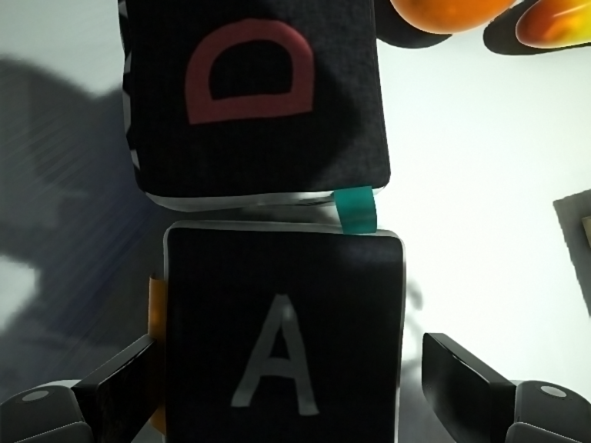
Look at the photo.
Along the camera's viewing axis, the spot at pixel (404, 232) is 0.174m out.
The spot at pixel (162, 129) has a depth from the camera of 0.090m.
The camera is separated from the spot at pixel (199, 348) by 0.093m.
The camera sees the spot at pixel (164, 134) at a depth of 0.090m.
The spot at pixel (278, 67) is at a depth of 0.092m.
The distance between the lens and the spot at pixel (338, 112) is 0.092m.
The distance from the spot at pixel (387, 14) to the spot at pixel (338, 112) is 0.123m.
The range from the camera to the spot at pixel (387, 14) is 0.172m.
